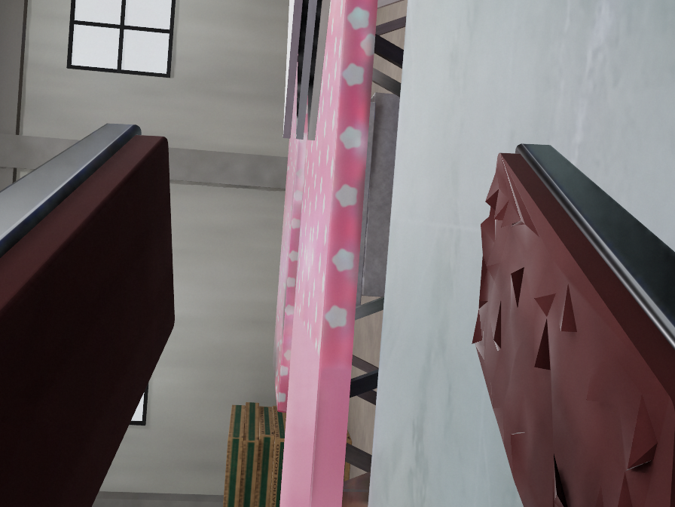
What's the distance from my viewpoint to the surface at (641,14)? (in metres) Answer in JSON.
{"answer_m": 0.402}

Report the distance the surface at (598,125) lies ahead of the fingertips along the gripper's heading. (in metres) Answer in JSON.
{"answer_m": 0.367}

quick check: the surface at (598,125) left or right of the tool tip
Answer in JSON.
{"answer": "right"}

